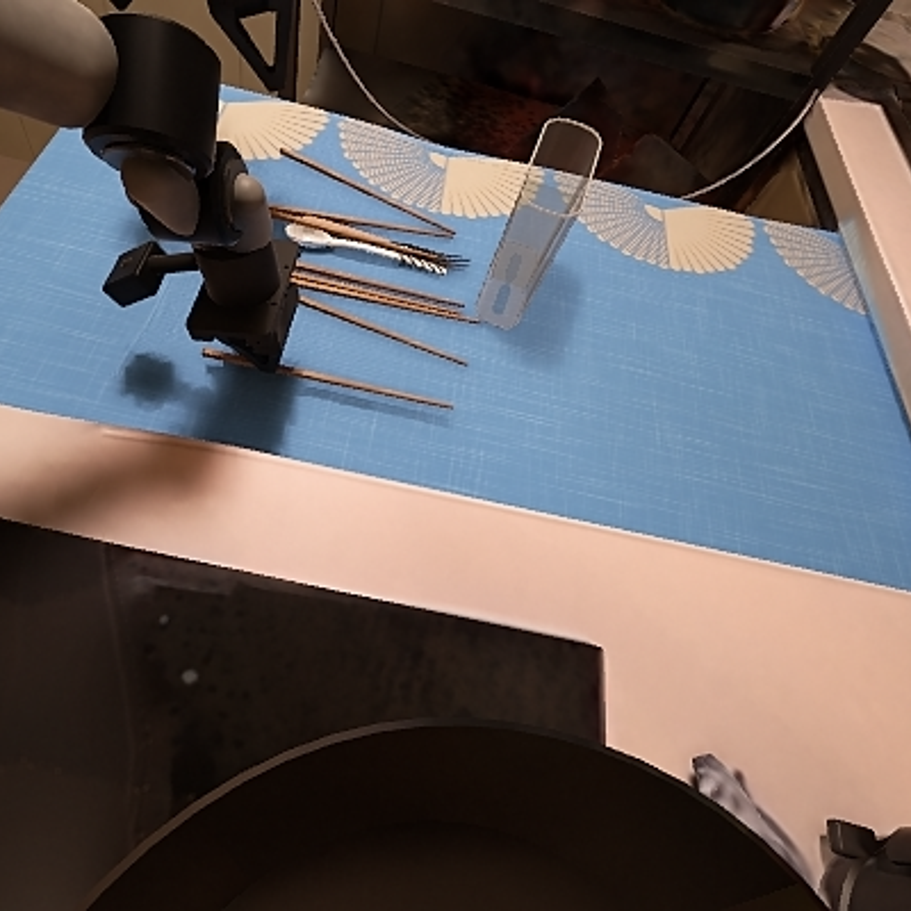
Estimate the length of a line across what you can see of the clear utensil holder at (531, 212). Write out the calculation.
Actual size ≈ 5.2 cm
Edges: (510, 214), (566, 235)
Apparent size = √((566 - 510)² + (235 - 214)²) = 60 px
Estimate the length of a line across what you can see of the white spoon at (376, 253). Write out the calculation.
Actual size ≈ 17.6 cm
Edges: (285, 231), (445, 271)
Apparent size = √((445 - 285)² + (271 - 231)²) = 165 px
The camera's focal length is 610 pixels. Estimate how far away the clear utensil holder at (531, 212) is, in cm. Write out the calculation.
Distance from the camera = focal length × actual size / apparent size = 610 × 5.2 / 60 = 52.9 cm
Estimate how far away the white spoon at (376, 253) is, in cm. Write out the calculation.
Distance from the camera = focal length × actual size / apparent size = 610 × 17.6 / 165 = 65.1 cm
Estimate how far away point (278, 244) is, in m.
0.490
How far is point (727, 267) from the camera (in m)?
0.747
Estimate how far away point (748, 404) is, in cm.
64.1
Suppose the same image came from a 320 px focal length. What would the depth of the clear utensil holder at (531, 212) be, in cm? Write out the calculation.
Distance from the camera = focal length × actual size / apparent size = 320 × 5.2 / 60 = 27.7 cm
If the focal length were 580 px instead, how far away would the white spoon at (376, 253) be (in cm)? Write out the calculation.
Distance from the camera = focal length × actual size / apparent size = 580 × 17.6 / 165 = 61.9 cm
